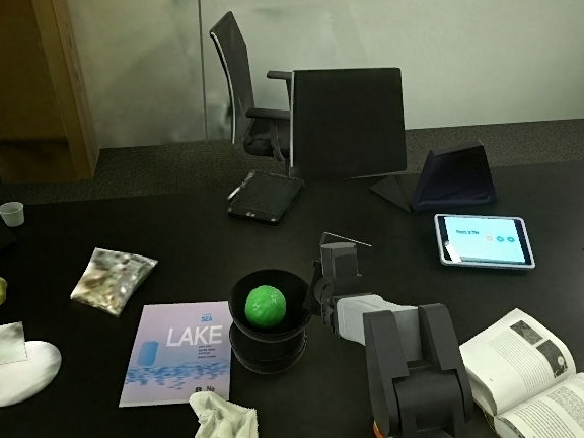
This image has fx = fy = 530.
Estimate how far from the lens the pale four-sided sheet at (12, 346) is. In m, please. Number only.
1.21
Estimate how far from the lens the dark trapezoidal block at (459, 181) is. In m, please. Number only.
1.68
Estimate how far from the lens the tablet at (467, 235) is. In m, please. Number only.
1.51
